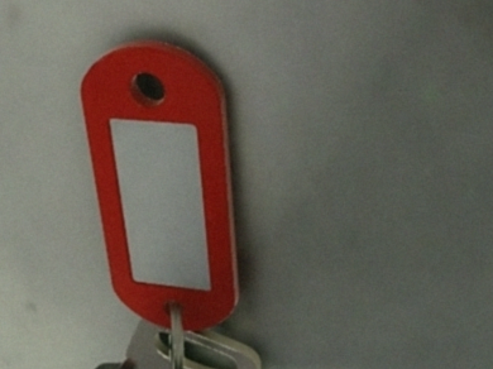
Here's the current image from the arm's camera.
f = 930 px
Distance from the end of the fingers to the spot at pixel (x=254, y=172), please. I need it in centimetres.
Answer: My estimate: 3.2 centimetres.
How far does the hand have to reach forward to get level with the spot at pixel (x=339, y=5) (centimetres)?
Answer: It's 1.9 centimetres.
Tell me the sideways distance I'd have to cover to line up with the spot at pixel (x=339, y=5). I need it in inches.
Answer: Something like 0.8 inches right.
